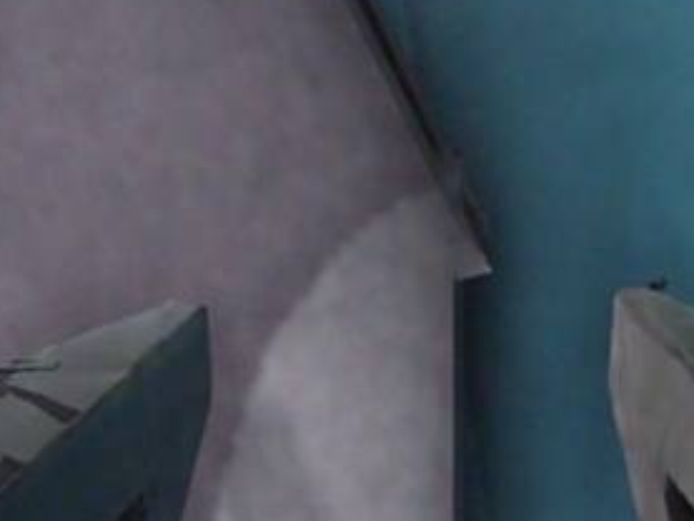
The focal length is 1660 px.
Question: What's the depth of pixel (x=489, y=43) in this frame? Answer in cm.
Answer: 18.8

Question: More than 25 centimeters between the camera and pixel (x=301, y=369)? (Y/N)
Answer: N

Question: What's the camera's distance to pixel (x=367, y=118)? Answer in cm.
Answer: 17.1

